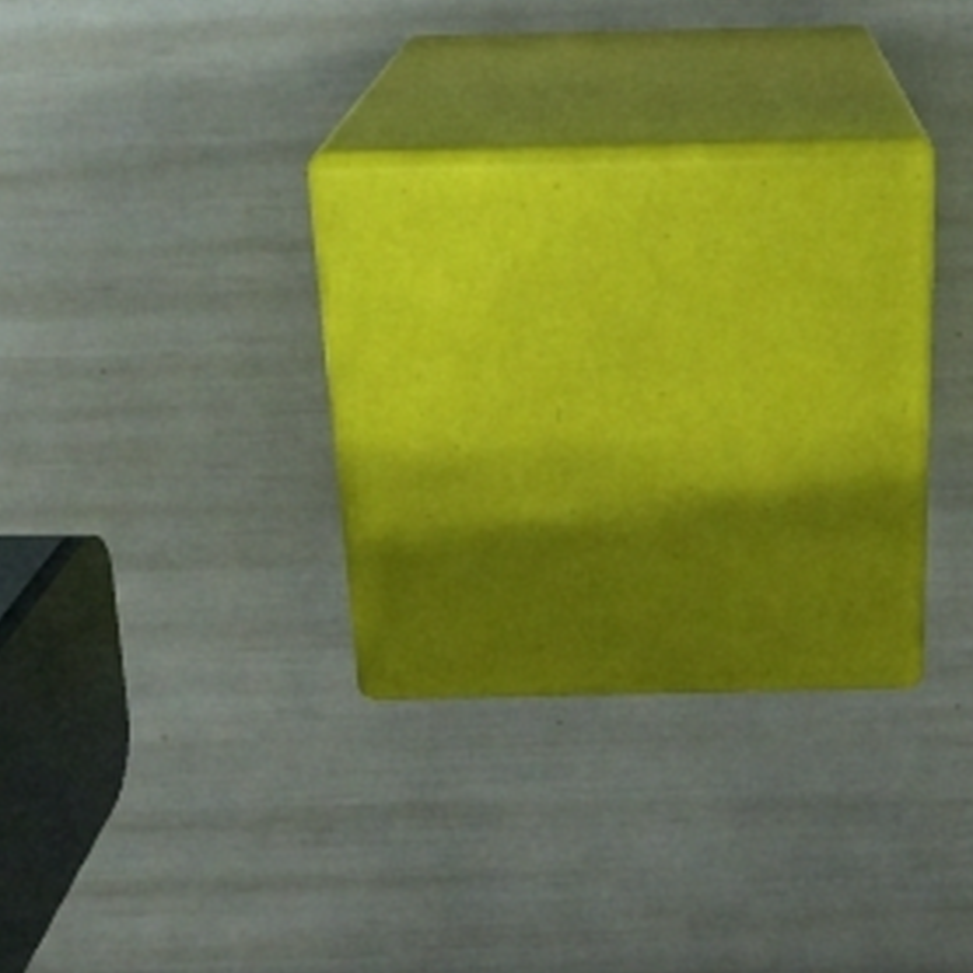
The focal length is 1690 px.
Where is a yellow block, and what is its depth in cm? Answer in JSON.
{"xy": [533, 432], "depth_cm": 13.8}
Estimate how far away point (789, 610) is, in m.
0.143
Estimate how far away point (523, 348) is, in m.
0.136
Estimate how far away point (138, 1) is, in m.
0.177
